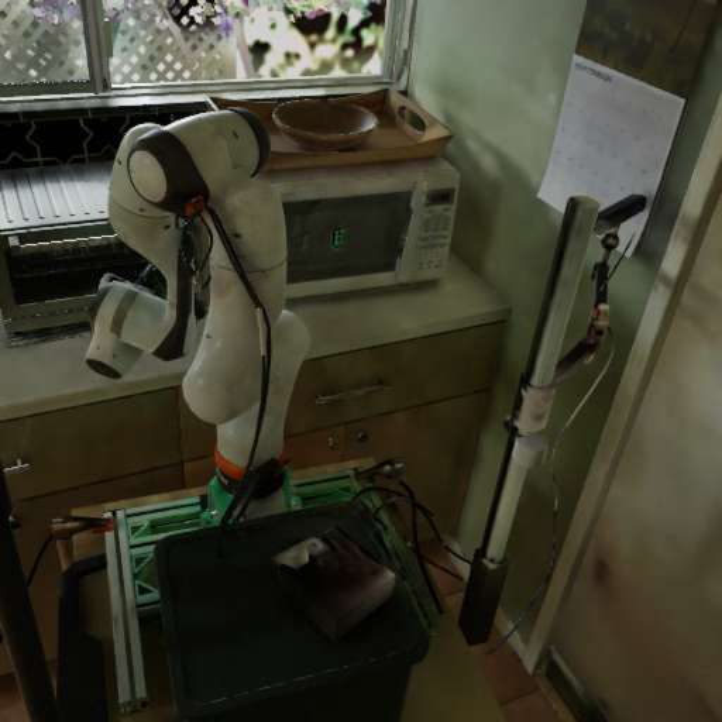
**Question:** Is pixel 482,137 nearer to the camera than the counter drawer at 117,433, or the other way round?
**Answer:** counter drawer at 117,433

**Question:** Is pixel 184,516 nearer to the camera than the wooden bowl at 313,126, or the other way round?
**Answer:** pixel 184,516

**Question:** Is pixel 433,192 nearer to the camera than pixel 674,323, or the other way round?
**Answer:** pixel 674,323

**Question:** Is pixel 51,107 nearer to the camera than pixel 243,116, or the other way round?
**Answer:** pixel 243,116

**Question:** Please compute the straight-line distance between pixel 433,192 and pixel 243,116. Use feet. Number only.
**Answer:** 2.5

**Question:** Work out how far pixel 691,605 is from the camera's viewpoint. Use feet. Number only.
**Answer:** 5.1

